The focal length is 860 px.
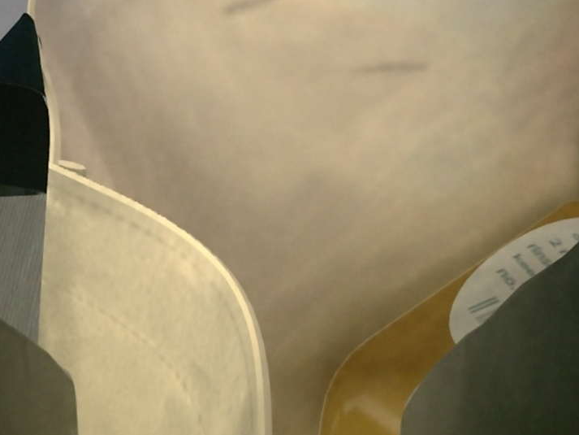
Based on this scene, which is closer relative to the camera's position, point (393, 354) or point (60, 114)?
point (60, 114)

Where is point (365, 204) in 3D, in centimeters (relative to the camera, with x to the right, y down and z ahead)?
(3.3, -0.6, 37.2)

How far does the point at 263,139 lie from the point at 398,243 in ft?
0.30

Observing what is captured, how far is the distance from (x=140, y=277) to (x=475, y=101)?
219 mm

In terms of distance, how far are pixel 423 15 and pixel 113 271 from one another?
0.622 ft

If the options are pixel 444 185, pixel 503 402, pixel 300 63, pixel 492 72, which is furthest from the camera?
pixel 444 185

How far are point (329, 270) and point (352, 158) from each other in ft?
0.17

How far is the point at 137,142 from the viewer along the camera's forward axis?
0.987 ft

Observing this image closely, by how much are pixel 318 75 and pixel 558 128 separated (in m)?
0.13

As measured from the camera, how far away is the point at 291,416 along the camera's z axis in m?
0.39

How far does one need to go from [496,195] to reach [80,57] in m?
0.22

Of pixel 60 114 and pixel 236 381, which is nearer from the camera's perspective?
pixel 236 381

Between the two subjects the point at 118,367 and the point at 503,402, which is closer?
the point at 503,402

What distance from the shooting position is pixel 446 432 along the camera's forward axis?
73 mm

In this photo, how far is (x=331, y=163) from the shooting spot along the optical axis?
1.165 ft

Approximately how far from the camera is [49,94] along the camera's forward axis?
21.8cm

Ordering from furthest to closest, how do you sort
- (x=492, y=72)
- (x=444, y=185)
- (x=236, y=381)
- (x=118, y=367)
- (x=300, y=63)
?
(x=444, y=185), (x=492, y=72), (x=300, y=63), (x=118, y=367), (x=236, y=381)

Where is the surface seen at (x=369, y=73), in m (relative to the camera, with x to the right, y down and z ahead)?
(0.032, -0.057, 0.339)

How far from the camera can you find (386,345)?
36.1 cm

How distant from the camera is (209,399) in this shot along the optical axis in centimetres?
17.2

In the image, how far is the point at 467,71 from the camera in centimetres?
35.0

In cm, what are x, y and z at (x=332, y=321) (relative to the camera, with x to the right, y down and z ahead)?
(1.9, 4.7, 38.9)

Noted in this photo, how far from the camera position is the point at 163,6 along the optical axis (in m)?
0.30
